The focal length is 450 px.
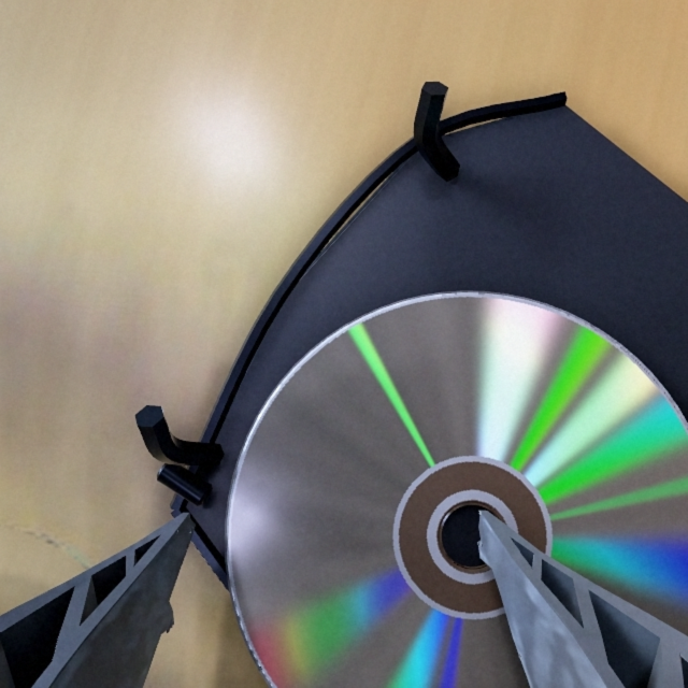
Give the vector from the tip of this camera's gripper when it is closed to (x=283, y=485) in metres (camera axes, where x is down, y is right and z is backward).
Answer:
(-0.010, -0.013, -0.009)

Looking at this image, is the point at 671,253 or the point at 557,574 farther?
the point at 671,253

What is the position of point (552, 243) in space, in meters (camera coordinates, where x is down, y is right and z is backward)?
(-0.026, 0.054, -0.117)

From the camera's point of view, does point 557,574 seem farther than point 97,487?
No

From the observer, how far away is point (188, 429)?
0.122m

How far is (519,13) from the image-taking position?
0.423 feet

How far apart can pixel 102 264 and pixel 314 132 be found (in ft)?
0.228

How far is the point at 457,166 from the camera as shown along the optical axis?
0.379 ft

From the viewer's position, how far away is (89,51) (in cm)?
12.8

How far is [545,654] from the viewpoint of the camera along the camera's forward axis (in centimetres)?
6.7

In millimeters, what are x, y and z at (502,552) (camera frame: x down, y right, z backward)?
(38, 29, -83)

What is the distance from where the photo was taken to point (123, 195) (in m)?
0.125

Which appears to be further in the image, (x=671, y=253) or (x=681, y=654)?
(x=671, y=253)

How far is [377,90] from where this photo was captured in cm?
12.7

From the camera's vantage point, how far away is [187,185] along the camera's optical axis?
12.6 cm

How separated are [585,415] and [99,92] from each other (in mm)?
157

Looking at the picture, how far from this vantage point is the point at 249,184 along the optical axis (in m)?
0.126

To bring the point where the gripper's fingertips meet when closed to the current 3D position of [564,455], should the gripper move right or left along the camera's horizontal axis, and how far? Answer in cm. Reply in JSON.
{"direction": "right", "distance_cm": 5.6}

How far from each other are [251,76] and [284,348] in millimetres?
79

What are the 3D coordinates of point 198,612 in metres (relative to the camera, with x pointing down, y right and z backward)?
(0.071, -0.038, -0.119)

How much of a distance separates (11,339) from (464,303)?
122mm

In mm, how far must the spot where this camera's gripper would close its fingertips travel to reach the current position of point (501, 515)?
41

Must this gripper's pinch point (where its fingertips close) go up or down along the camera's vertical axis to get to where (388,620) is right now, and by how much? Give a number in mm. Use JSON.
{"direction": "down", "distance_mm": 22}

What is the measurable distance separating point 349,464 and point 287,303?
4.3cm

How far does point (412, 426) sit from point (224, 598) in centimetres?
6.8
